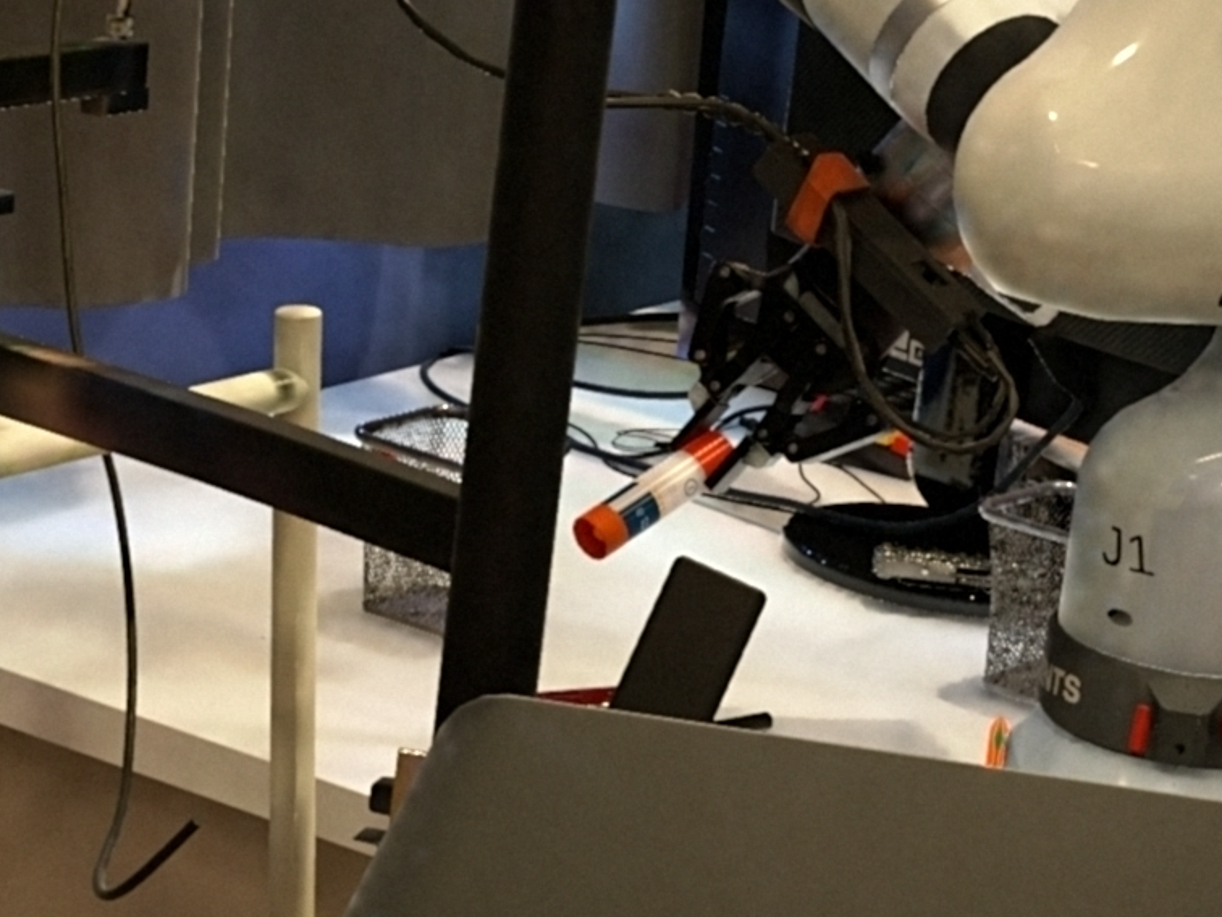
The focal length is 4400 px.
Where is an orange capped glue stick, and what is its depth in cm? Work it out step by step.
Position in the image: (590, 529)
Edges: (578, 546), (699, 465)
Size in the image = sqrt((699 - 578)^2 + (546 - 465)^2) = 146 px
Actual size: about 8.1 cm
Depth = focal length * actual size / size in the image = 4400 * 8.1 / 146 = 244.1 cm
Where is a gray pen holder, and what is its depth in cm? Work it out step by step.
Position in the image: (998, 678)
Edges: (1000, 693), (1030, 480)
Size in the image = sqrt((1030 - 1000)^2 + (693 - 480)^2) = 215 px
Actual size: about 12.5 cm
Depth = focal length * actual size / size in the image = 4400 * 12.5 / 215 = 255.8 cm
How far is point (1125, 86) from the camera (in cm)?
177.3
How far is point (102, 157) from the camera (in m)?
2.563
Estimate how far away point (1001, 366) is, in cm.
226.5
